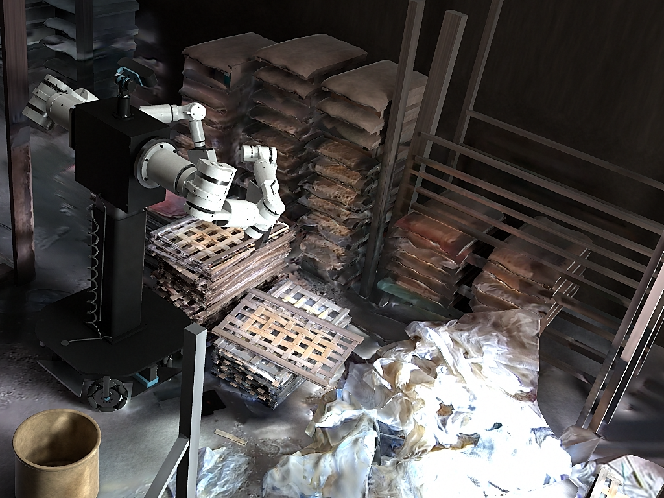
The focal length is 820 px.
> Give me the range from the camera to the crumpled plastic sheet near (345,425).
Options: 18 ft | 10 ft | 6 ft
10 ft
> Need depth of the woven lattice tray near (205,251) from the camera.
Options: 11 ft | 6 ft
11 ft
> I'd like the distance from the camera to the point at (113,336).
Options: 15 ft | 10 ft | 21 ft
10 ft
> how about the point at (194,407), is it farther than 2.4 ft from the camera
Options: Yes | No
Yes
